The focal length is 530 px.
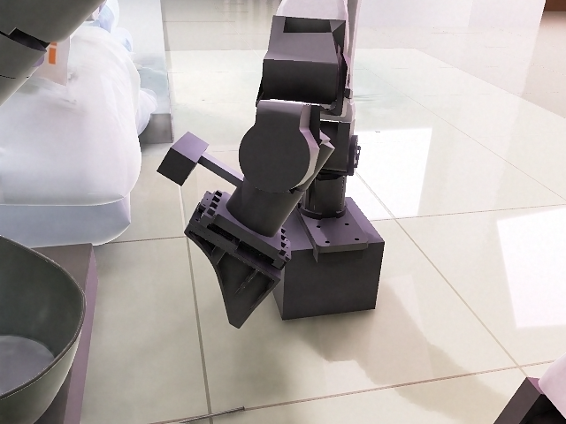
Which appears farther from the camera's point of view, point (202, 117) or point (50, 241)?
point (202, 117)

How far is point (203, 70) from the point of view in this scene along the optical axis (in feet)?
6.651

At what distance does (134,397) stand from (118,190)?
0.288 meters

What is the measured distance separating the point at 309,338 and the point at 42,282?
1.128 ft

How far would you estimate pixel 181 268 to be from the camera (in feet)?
2.796

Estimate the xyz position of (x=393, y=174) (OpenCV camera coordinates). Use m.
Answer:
(0.256, -0.087, 1.215)

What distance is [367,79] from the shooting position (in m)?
1.994

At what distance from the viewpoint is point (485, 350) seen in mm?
709

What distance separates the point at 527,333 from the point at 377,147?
71.1 cm

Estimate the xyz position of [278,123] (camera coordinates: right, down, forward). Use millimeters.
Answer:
(-4, -68, 402)

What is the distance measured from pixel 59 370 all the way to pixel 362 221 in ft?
1.487

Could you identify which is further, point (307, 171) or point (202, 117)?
point (202, 117)

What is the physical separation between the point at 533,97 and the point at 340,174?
4.712 feet

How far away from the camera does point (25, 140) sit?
0.716 metres

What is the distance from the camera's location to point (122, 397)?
0.618 metres

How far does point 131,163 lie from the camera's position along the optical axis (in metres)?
0.794

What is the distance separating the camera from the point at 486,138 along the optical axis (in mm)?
1455

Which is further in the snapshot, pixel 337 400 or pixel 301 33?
pixel 337 400

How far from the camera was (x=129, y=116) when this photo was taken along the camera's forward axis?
86.6 cm

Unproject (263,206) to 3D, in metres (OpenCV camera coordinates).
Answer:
(-0.018, -0.005, 0.482)

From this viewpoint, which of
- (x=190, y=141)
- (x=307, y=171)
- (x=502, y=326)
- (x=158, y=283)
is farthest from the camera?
(x=158, y=283)

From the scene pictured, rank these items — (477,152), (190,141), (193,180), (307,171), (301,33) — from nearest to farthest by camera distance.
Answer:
1. (307,171)
2. (301,33)
3. (190,141)
4. (193,180)
5. (477,152)

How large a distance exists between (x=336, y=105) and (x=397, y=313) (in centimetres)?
40.9
